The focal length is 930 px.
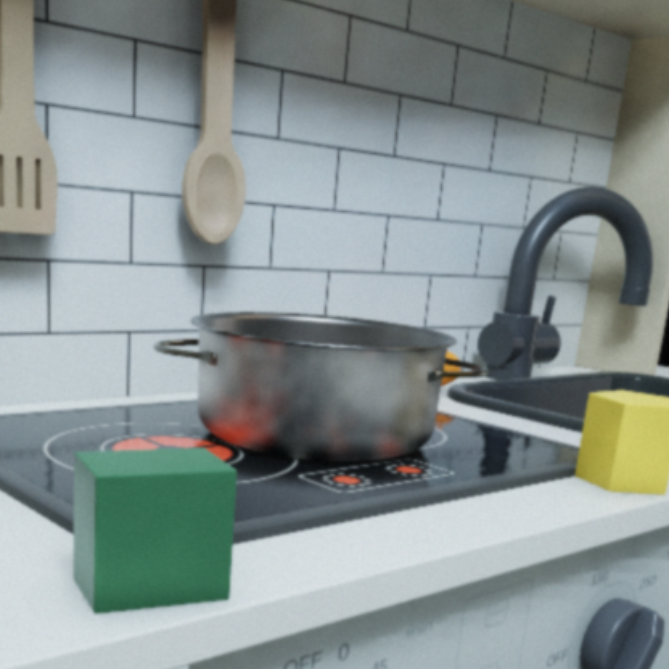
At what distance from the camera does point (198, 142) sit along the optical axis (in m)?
0.520

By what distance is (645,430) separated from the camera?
40.3cm

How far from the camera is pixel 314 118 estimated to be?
0.597 metres

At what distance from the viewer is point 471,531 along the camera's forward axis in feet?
1.088

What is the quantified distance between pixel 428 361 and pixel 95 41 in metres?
0.240

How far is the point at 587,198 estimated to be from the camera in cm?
71.4

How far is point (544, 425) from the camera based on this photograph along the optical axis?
54.6 centimetres

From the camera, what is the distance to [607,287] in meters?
0.809

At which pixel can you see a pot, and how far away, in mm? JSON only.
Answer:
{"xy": [311, 407], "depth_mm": 385}

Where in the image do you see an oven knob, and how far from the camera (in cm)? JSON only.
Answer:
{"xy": [607, 660], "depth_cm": 38.7}

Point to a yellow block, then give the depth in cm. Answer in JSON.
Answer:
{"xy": [608, 459], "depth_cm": 40.7}

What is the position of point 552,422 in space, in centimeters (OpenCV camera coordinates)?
(12.5, 5.3, 54.7)

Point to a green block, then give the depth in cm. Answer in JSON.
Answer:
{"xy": [131, 550], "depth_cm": 23.3}

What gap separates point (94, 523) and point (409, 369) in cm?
19.4

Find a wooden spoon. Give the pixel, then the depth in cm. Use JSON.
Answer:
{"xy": [213, 166], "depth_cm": 52.0}

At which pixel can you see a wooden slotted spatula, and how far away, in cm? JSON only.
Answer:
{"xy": [23, 179], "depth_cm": 44.8}

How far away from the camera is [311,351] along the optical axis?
38.1 cm

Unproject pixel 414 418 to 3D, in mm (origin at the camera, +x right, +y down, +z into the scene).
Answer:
(34, 38, 405)
